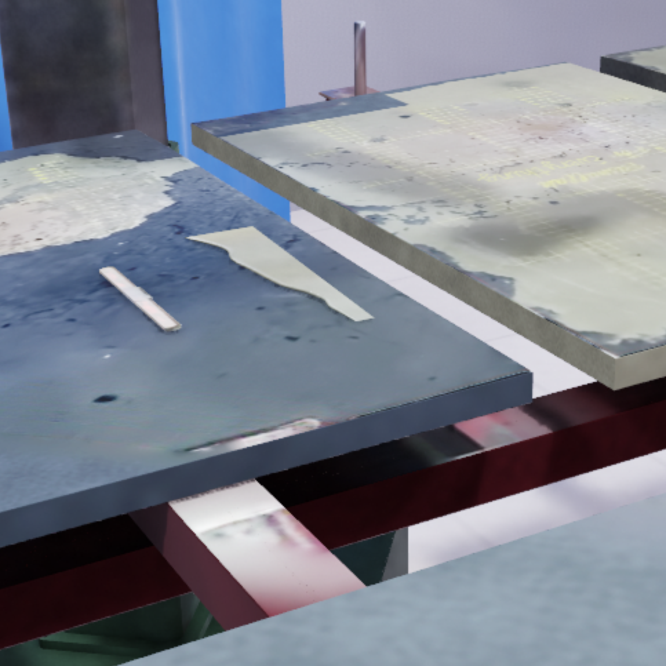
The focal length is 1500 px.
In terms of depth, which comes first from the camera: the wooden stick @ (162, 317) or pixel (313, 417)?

Pixel (313, 417)

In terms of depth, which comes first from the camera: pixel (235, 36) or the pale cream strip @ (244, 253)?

The pale cream strip @ (244, 253)

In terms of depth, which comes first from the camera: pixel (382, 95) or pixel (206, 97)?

Pixel (382, 95)

